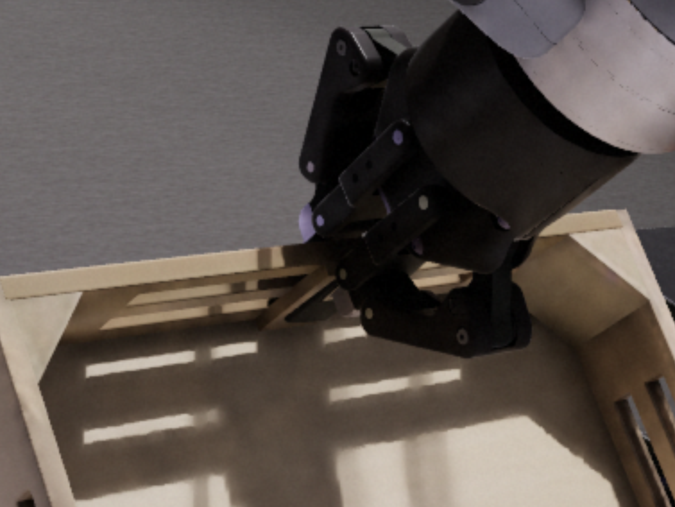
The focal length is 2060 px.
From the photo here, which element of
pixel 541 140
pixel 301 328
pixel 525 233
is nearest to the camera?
pixel 541 140

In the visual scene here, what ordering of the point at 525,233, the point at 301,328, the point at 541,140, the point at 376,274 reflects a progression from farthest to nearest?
the point at 301,328 → the point at 376,274 → the point at 525,233 → the point at 541,140

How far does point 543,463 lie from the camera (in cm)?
82.0

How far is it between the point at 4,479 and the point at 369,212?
0.166 meters

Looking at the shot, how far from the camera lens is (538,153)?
25.02 inches

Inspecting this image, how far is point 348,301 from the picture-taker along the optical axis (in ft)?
2.428

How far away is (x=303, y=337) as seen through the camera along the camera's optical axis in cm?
78.1

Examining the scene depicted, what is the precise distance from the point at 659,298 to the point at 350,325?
0.129 m

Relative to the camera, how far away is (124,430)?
0.717 metres

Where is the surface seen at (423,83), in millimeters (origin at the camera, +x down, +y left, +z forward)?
(-54, -28, 658)

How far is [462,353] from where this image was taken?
687 millimetres

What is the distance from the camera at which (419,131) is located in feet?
2.159

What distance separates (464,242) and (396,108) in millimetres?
55

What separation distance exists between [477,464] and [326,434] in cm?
6.9

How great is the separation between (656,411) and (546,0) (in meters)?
0.277

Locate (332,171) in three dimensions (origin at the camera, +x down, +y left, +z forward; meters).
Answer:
(-0.030, 0.002, 0.740)

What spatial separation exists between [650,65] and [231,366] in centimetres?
22.9

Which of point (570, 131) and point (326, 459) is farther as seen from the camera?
point (326, 459)

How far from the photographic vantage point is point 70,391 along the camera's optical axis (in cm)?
71.2

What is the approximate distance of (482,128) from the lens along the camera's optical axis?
2.098ft

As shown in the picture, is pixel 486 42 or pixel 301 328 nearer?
pixel 486 42

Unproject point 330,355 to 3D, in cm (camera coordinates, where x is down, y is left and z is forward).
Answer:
(3.9, 0.3, 78.4)
